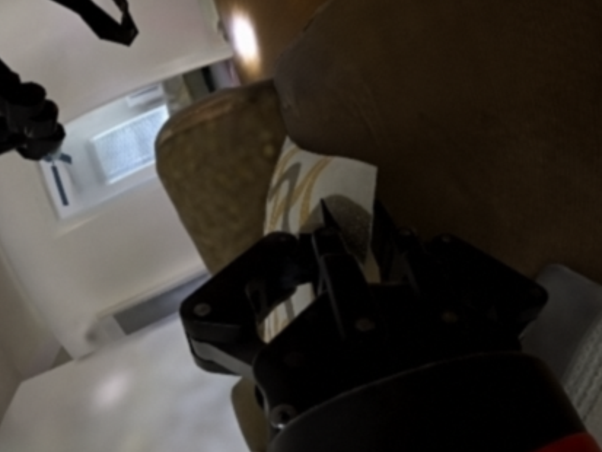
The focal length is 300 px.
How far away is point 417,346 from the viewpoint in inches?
2.98

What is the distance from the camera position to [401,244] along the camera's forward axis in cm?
11.9

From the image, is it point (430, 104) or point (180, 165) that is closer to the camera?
point (430, 104)

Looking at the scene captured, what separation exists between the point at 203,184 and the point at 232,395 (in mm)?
632

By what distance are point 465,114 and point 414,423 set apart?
0.773ft

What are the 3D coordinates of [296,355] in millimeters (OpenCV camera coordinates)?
(-1, 34, 74)

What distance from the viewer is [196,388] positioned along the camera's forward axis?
3.787 ft

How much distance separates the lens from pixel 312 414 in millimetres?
46

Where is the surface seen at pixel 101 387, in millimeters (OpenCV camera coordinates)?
(-1107, 924, 1269)

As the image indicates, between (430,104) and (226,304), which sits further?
(430,104)

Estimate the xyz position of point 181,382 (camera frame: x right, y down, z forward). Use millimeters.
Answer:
(-552, 741, 1209)

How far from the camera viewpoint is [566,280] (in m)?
0.157

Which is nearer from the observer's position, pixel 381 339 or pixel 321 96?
pixel 381 339

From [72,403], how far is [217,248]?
1.578m

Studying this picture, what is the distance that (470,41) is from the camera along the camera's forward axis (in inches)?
6.44

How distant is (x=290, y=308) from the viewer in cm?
21.5

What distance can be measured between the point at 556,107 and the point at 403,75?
145 mm

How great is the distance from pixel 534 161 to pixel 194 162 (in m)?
0.527

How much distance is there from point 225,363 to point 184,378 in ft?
4.718

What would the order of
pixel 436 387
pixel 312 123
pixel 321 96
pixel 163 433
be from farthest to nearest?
pixel 163 433
pixel 312 123
pixel 321 96
pixel 436 387

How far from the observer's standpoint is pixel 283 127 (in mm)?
566

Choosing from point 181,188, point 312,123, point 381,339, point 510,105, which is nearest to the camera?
point 381,339

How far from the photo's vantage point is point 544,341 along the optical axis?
0.139m
